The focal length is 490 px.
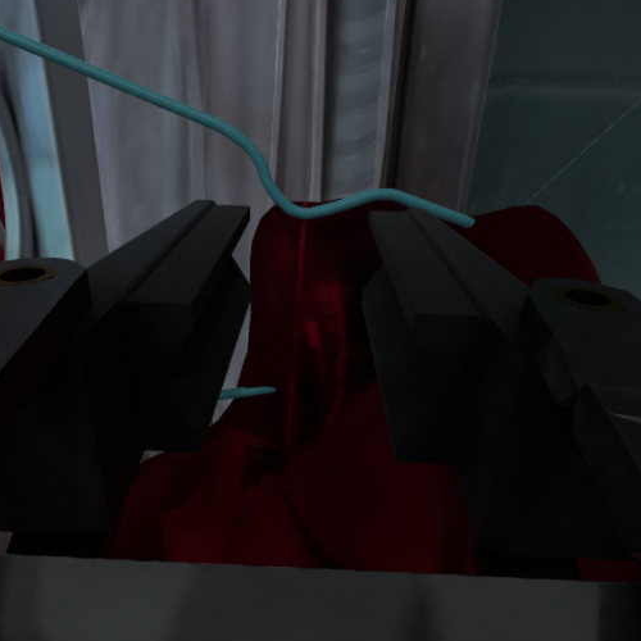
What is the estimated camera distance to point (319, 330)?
13.6 centimetres

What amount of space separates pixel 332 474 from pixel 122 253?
8.9cm

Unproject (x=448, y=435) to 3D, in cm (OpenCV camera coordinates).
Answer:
(1.6, 1.5, 6.3)

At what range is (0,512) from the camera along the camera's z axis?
0.169ft

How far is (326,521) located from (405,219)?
0.086 metres

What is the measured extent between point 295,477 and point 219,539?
29 millimetres

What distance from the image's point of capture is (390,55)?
0.377m

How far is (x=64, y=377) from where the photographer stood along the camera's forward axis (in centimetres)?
4.5

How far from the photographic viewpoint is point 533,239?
0.392 feet

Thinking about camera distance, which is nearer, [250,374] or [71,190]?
[250,374]

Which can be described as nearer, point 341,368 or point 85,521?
point 85,521

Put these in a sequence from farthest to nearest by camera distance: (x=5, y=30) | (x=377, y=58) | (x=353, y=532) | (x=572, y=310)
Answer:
(x=377, y=58)
(x=353, y=532)
(x=5, y=30)
(x=572, y=310)

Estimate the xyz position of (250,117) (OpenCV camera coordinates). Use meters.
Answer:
(-0.047, -0.136, 0.320)

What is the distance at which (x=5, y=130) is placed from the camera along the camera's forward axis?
0.194 m

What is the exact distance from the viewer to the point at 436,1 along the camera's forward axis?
0.421 metres

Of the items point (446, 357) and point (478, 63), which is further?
point (478, 63)

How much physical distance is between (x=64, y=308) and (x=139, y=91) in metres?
0.095

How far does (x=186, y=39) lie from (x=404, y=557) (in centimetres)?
35.7

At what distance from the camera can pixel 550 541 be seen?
0.174ft

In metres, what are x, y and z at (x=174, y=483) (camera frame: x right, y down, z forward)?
(-0.043, 0.048, 0.142)

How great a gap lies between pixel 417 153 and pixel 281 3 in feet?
0.719

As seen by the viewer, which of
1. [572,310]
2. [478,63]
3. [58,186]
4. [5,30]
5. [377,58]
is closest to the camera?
[572,310]

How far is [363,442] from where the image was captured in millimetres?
131
